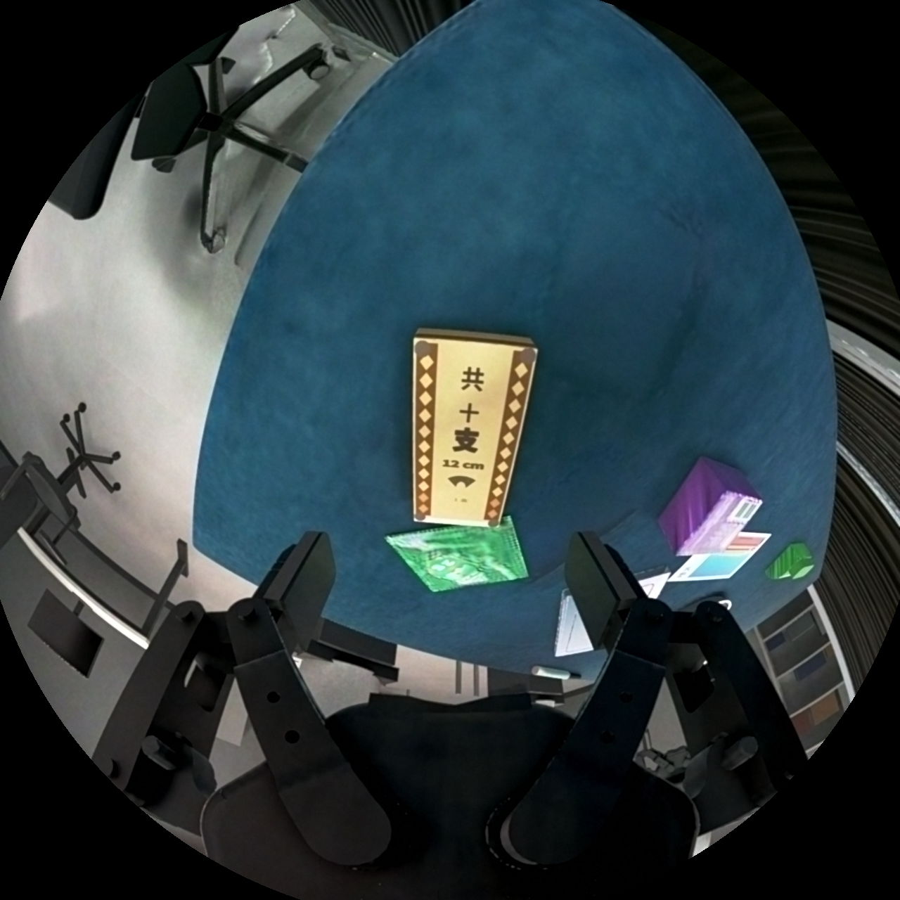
What lateral offset do the fingertips have to make up to be aligned with the green packet?
Right 24 mm
Is the spot at column 326, row 152 on the left or right of the gripper as seen in the photo?
Left
Tell me the distance from the viewpoint to the purple box @ column 699, row 504.
185 mm
the spot at column 531, row 550 or the spot at column 434, row 103 closer to fingers
The spot at column 531, row 550
Give the up/down error between the gripper's forward axis and the green packet, measured in the wrist camera view.
Down 98 mm
